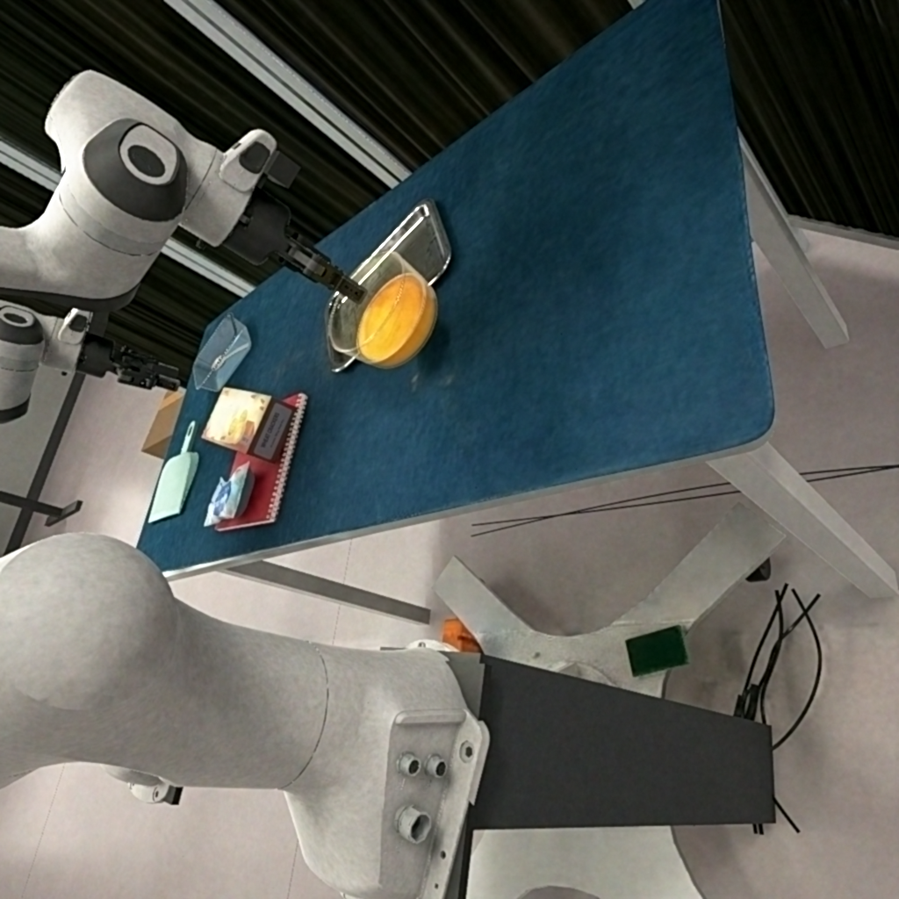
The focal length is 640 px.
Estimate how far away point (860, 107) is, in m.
0.85
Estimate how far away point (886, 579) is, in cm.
93.1
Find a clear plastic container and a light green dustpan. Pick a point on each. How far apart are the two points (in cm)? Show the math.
Clear plastic container: pixel (222, 341), depth: about 129.9 cm
Light green dustpan: pixel (171, 478), depth: about 122.4 cm
Offset in the image plane: about 28.7 cm
Depth offset = 129.9 - 122.4 = 7.5 cm
Distance = sqrt(offset in the image plane^2 + depth offset^2) = sqrt(28.7^2 + 7.5^2) = 29.7 cm
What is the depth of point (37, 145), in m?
1.18
